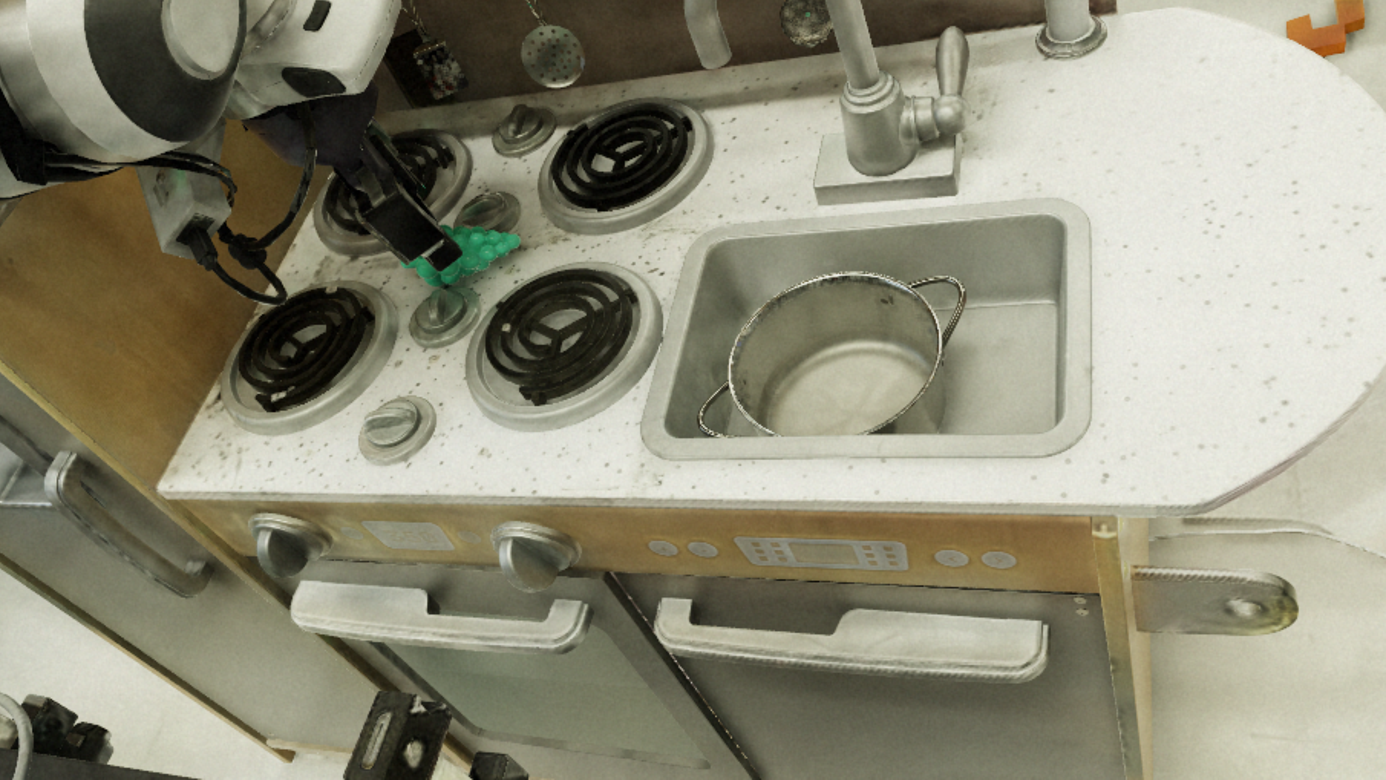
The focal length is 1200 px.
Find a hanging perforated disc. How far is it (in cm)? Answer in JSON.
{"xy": [536, 74], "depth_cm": 87.3}
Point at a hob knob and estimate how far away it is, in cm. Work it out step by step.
Location: (394, 414)
Opposite edges: (367, 438), (417, 408)
Span in pixels = √((417 - 367)² + (438 - 408)²) = 58 px
True span ≈ 3.7 cm
Depth = focal length · true span / span in pixels = 1200 · 3.7 / 58 = 76.6 cm
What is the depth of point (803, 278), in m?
0.794
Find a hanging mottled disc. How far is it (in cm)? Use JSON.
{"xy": [815, 20], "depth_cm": 79.4}
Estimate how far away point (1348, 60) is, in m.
1.477
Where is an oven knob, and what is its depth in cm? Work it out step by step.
Location: (279, 557)
Opposite edges: (257, 550), (322, 550)
Span in pixels = 322 - 257 = 65 px
True span ≈ 4.2 cm
Depth = focal length · true span / span in pixels = 1200 · 4.2 / 65 = 77.5 cm
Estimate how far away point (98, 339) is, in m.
0.781
